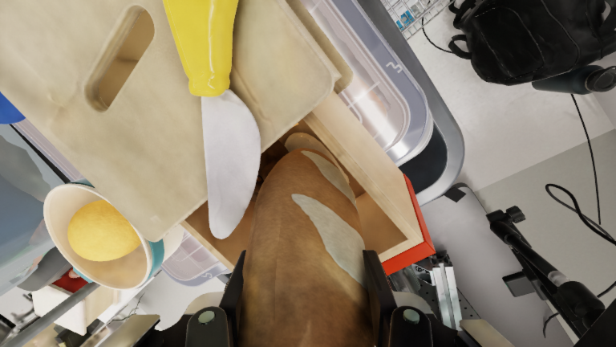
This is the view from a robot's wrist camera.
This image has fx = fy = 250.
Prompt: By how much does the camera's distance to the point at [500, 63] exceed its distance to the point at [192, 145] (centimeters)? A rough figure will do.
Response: 77 cm.

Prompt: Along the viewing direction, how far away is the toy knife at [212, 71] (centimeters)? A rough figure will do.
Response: 9 cm.

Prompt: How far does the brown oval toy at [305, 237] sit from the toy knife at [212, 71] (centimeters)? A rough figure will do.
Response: 7 cm.

